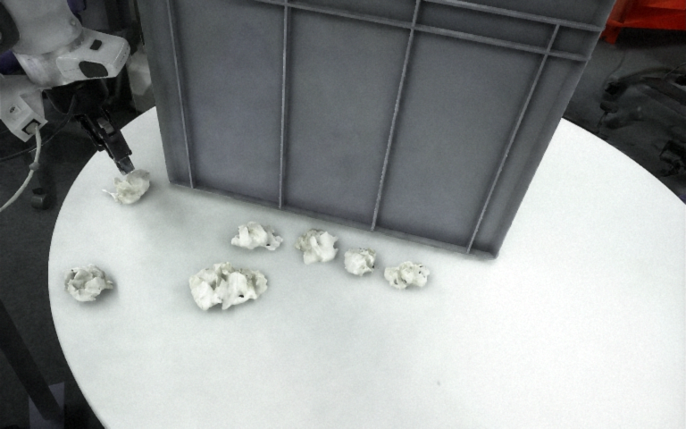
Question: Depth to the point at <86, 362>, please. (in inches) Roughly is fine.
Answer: About 23 inches.

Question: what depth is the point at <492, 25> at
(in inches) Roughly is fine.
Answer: About 22 inches.

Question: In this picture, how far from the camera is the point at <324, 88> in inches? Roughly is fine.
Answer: About 26 inches.

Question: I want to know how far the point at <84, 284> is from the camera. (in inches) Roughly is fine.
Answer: About 25 inches.

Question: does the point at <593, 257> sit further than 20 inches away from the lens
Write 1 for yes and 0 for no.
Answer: 1

